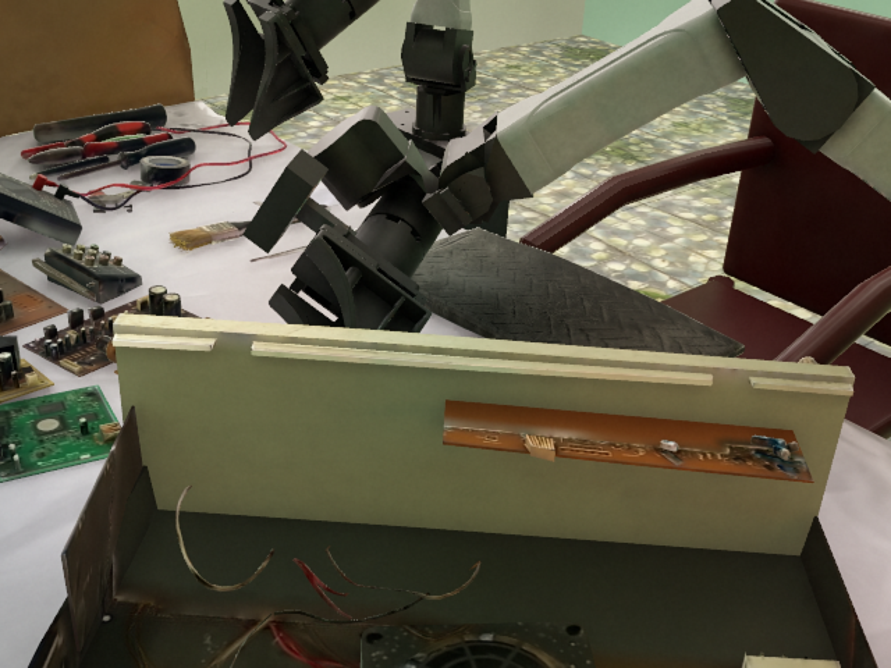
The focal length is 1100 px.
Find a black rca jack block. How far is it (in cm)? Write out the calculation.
Position in the image: (74, 266)
Edges: (46, 250), (132, 289)
Apparent span = √((132 − 46)² + (289 − 250)²) = 94 px
Physical span ≈ 8.6 cm
Distance from the camera = focal length × physical span ÷ apparent span = 1100 × 8.6 ÷ 94 = 100.6 cm
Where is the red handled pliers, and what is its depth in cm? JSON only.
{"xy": [74, 150], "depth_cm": 129.1}
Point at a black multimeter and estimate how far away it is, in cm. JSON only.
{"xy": [21, 199], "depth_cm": 106.1}
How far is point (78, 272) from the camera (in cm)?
99.2
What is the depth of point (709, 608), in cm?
67.1
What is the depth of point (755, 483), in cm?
69.7
